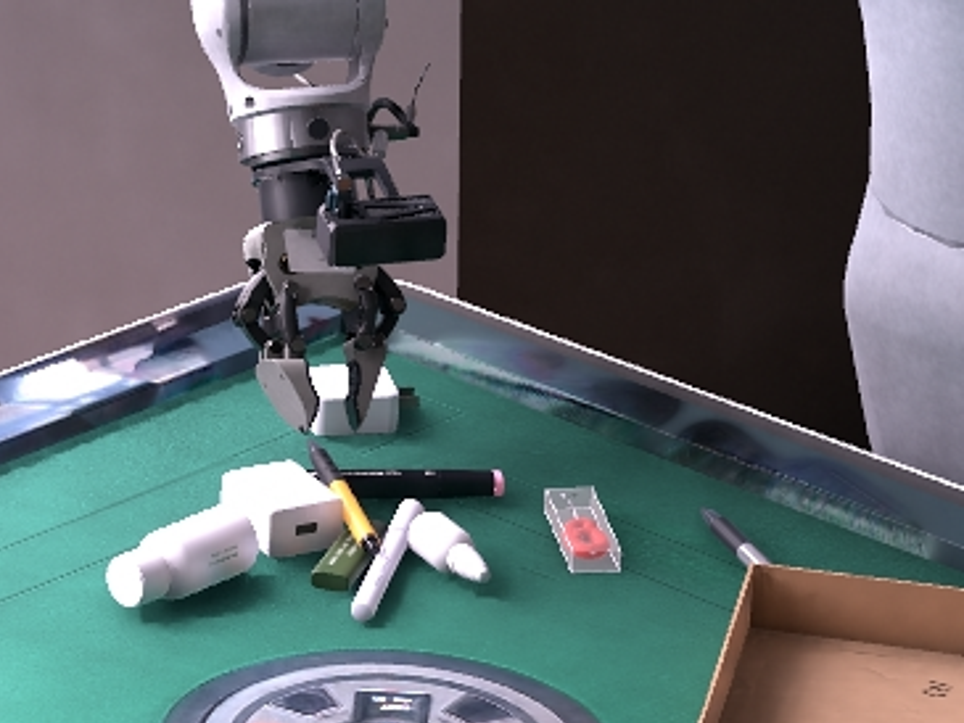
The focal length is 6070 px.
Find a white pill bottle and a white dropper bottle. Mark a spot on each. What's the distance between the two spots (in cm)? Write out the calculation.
White pill bottle: at (180, 544), depth: about 335.4 cm
White dropper bottle: at (423, 536), depth: about 341.3 cm
Offset across the image: about 13.7 cm
Depth offset = 341.3 - 335.4 = 5.9 cm
Distance = sqrt(offset across the image^2 + depth offset^2) = sqrt(13.7^2 + 5.9^2) = 14.9 cm
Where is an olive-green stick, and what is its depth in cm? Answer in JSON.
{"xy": [344, 552], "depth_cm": 340.9}
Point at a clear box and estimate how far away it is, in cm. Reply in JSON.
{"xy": [600, 547], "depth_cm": 342.0}
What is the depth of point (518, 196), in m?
4.837
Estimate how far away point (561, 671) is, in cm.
330.2
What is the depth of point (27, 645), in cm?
331.6
